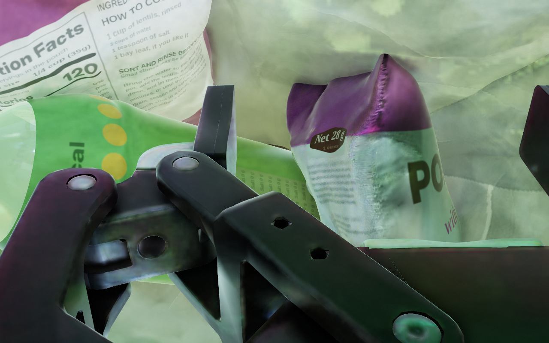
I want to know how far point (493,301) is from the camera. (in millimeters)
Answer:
Point (493,301) sits about 88 millimeters away.
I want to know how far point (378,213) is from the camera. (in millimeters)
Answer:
Point (378,213) sits about 205 millimeters away.
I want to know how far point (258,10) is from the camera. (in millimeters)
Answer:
Point (258,10) sits about 202 millimeters away.
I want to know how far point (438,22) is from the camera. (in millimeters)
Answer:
Point (438,22) sits about 173 millimeters away.
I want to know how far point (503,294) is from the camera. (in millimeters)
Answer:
Point (503,294) sits about 89 millimeters away.
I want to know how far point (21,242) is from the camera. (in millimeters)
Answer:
Point (21,242) sits about 95 millimeters away.
